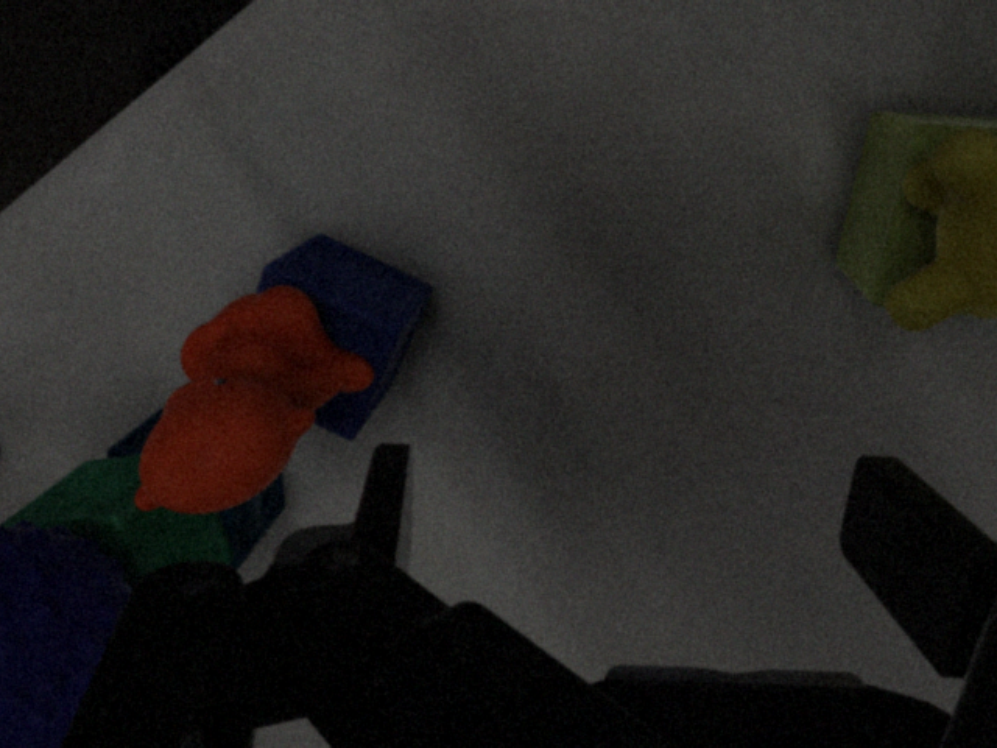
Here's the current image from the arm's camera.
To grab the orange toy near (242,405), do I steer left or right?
Left
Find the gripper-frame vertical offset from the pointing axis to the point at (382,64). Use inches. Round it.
Up by 3 inches
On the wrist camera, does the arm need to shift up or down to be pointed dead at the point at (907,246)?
Up
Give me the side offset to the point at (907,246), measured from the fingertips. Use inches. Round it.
Right by 4 inches
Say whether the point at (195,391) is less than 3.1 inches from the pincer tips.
No
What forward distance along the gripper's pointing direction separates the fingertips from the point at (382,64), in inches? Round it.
7 inches
